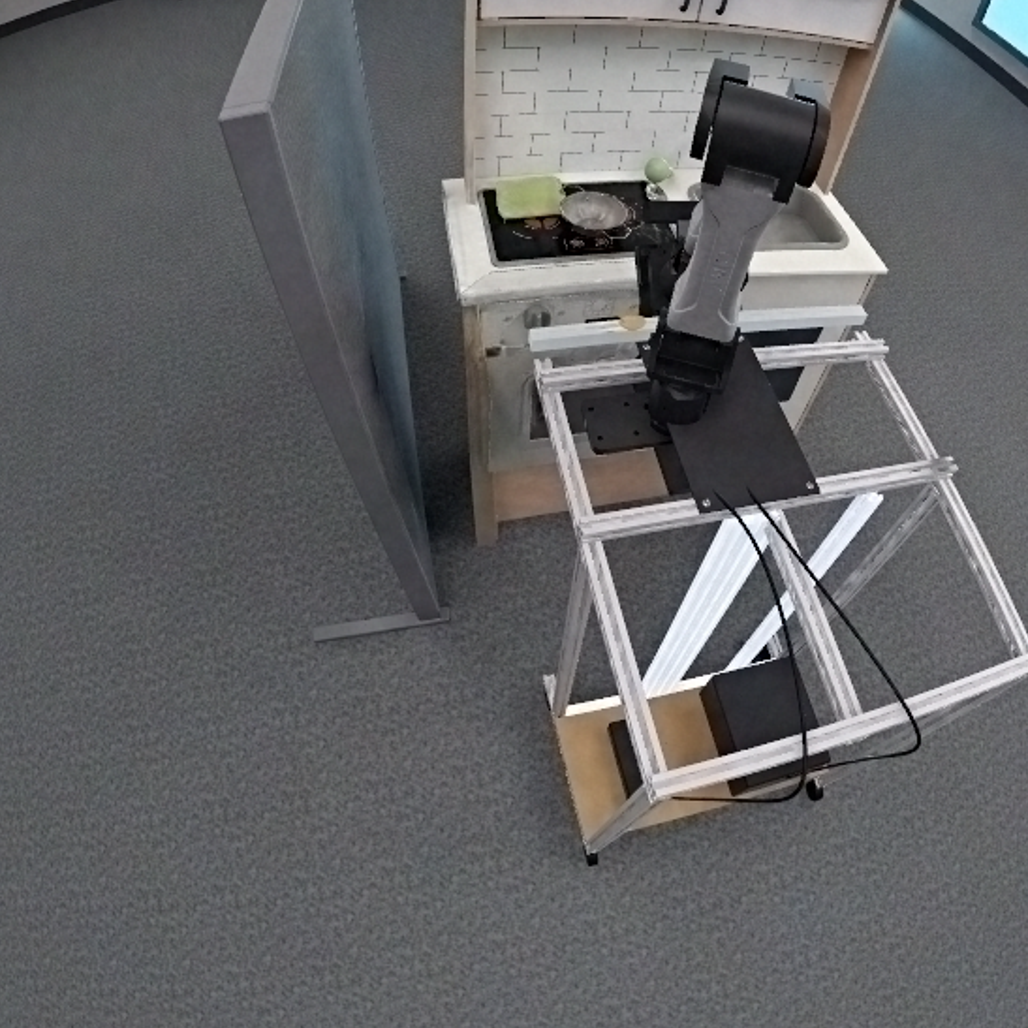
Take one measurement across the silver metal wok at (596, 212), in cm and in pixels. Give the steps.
Physical span ≈ 9.4 cm
Endpoints: (560, 209), (627, 215)
Apparent span = √((627 − 560)² + (215 − 209)²) = 67 px
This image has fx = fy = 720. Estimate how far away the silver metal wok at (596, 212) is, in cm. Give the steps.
Distance = focal length × physical span / apparent span = 720 × 9.4 / 67 = 101.0 cm
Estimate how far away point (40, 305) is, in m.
1.648
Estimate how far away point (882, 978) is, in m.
1.059
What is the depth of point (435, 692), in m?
1.266
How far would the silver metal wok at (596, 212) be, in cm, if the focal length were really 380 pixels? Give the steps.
Distance = focal length × physical span / apparent span = 380 × 9.4 / 67 = 53.3 cm
